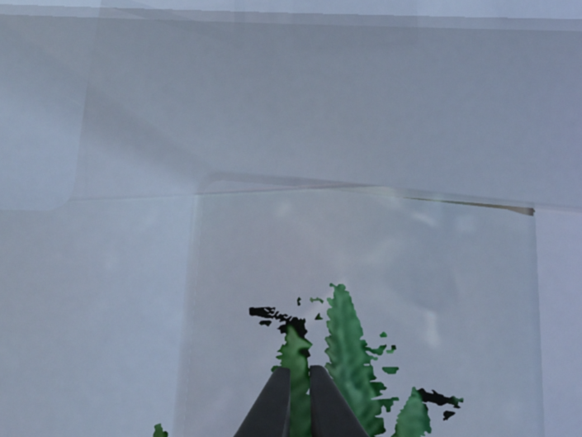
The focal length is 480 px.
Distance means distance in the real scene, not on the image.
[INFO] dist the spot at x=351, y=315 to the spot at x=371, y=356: 1.3 cm
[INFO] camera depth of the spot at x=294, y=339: 10.9 cm
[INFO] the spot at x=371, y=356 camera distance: 13.5 cm
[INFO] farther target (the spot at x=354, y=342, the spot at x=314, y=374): the spot at x=354, y=342
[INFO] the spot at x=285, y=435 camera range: 8.2 cm
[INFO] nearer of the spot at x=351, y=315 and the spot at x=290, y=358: the spot at x=290, y=358
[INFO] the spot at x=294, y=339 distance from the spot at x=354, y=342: 3.3 cm
